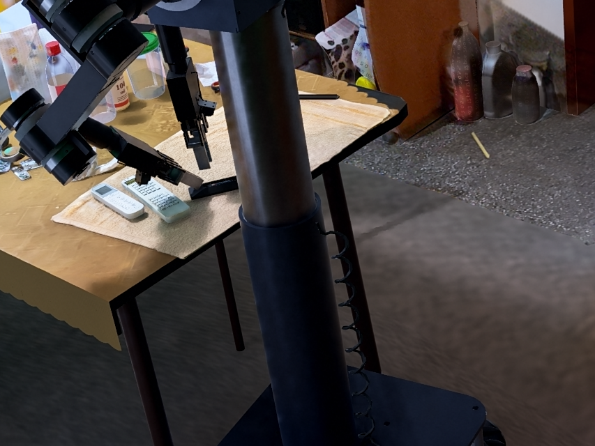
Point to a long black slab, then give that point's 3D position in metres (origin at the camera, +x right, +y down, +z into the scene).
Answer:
(204, 188), at (-0.188, -0.069, 2.739)

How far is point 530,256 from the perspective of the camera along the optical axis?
3793 mm

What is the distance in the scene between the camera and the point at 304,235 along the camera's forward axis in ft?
8.216

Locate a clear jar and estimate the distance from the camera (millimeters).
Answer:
[148,85], 3140 millimeters

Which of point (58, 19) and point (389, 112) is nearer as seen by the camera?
point (58, 19)

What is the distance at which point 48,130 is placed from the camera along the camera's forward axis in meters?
2.101

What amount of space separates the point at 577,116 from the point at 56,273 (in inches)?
92.05

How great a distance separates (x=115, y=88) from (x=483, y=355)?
1.147 meters

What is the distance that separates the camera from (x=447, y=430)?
281.6cm

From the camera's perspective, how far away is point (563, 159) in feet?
13.815

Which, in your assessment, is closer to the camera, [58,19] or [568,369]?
[58,19]

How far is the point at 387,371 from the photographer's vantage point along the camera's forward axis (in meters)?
3.449

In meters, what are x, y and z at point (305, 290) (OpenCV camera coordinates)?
(0.016, 0.128, 2.561)

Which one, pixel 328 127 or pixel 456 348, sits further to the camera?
pixel 456 348

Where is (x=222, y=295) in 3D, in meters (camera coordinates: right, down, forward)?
(-0.211, 0.206, 3.841)

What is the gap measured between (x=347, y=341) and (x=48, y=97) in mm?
1016

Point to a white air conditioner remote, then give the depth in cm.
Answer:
(117,200), 274.5 cm

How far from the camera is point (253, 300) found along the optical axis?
3799mm

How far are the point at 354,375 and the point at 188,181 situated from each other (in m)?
0.615

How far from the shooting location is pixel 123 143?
8.482ft
